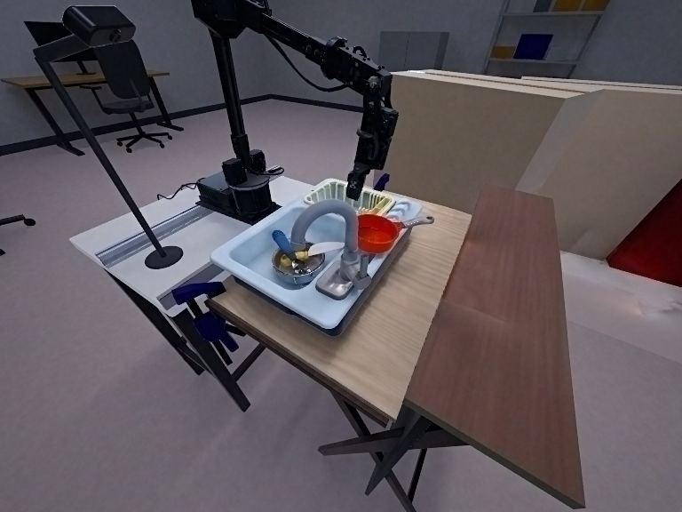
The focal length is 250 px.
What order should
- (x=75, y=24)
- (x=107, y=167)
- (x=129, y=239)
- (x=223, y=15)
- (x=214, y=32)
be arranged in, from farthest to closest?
(x=129, y=239) → (x=107, y=167) → (x=214, y=32) → (x=223, y=15) → (x=75, y=24)

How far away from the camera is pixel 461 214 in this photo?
0.70 meters

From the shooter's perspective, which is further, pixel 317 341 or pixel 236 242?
pixel 236 242

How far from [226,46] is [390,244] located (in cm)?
43.9

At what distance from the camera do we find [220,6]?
1.120ft

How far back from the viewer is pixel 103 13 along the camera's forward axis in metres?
0.30

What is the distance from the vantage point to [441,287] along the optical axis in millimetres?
494

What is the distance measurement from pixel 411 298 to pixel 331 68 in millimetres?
398

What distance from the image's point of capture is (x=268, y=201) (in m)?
0.62

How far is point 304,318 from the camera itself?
409 millimetres

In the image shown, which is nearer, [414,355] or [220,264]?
[414,355]

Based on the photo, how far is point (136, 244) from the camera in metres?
0.56

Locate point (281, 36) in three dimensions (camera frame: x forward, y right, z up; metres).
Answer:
(0.356, -0.087, 0.318)

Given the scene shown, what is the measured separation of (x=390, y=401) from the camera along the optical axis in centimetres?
33.8

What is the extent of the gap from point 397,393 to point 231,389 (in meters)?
0.73

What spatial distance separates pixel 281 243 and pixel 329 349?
0.22 metres

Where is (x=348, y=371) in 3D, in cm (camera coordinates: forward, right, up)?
(36.8, 1.1, -17.2)
